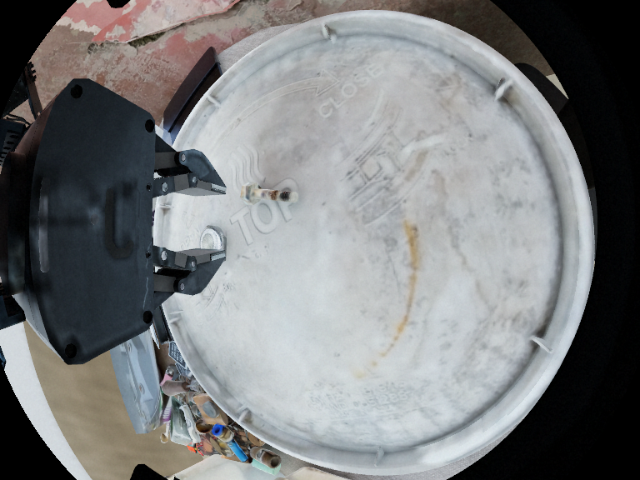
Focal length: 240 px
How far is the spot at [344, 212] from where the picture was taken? About 6 inches.
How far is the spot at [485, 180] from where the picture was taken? About 4 inches.
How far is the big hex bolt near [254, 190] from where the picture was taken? About 7 inches.
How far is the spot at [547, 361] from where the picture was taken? About 3 inches.
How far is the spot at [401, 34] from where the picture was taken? About 5 inches.
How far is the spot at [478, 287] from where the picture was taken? About 5 inches.
